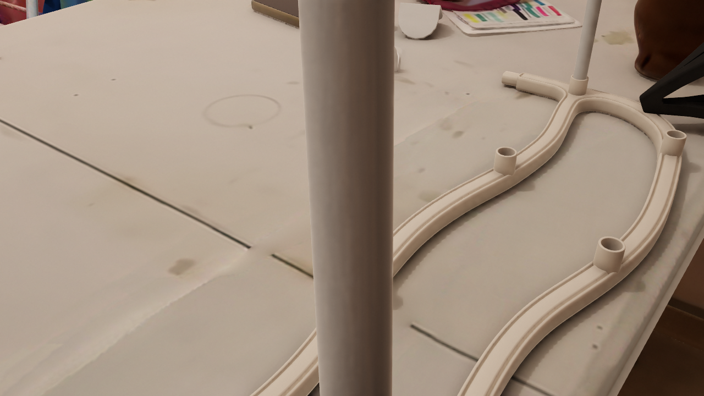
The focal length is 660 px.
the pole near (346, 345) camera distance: 8.8 centimetres
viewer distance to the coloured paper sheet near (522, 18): 73.9 centimetres
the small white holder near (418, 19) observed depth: 69.7 centimetres
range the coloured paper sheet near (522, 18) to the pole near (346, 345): 71.4 centimetres
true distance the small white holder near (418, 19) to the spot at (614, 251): 41.3 centimetres
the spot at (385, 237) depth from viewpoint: 8.3 centimetres
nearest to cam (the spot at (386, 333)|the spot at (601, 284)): the spot at (386, 333)
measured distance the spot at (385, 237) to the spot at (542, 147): 41.5 centimetres
